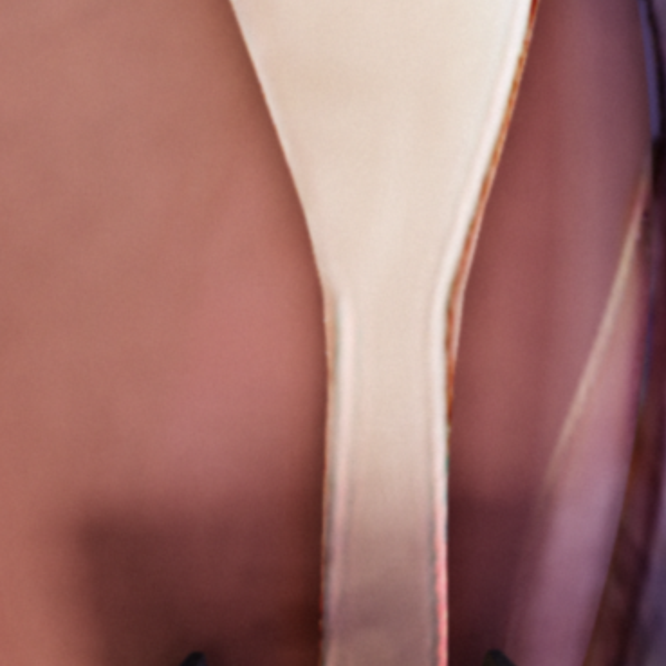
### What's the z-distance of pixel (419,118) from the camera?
10.5 cm, roughly.

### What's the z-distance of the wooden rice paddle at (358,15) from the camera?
10.0 cm, roughly.

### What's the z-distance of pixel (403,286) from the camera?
10.6 cm, roughly.

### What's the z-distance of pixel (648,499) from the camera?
11.2 cm, roughly.

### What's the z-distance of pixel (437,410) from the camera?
10.8 cm, roughly.

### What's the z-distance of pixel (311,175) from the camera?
10.4 cm, roughly.

